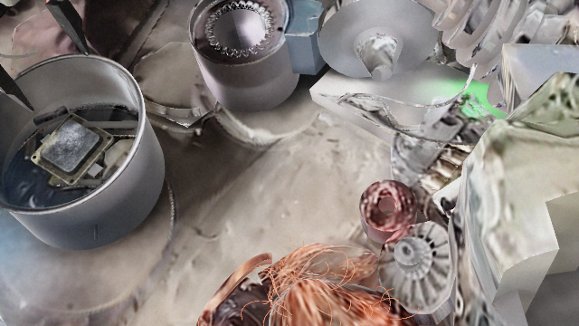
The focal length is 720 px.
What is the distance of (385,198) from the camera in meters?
0.677

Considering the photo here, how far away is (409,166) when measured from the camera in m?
0.714

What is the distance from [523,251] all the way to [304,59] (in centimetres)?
33.8

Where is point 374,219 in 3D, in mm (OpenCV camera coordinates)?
(79, 52, 663)

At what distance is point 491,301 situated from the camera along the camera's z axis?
567mm

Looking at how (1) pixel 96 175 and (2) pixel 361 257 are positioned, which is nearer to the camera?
(2) pixel 361 257

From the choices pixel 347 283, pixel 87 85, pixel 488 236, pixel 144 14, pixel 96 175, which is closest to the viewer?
pixel 488 236

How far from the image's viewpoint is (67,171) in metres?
0.704

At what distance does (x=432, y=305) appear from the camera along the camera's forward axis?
60.5cm

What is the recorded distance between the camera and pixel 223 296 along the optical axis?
65.7 centimetres

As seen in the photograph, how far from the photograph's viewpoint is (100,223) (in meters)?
0.686

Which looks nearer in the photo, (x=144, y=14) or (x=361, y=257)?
(x=361, y=257)

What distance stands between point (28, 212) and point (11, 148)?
0.431 ft

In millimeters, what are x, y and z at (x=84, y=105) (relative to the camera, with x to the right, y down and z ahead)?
(-216, -61, 759)

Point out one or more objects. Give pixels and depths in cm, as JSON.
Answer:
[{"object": "small red coil", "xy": [388, 194], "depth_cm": 67.5}, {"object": "grey impeller", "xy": [408, 272], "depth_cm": 62.9}]

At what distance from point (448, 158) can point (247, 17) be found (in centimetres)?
26.4

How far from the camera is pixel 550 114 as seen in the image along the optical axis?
0.556 meters

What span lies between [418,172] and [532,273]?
198 mm
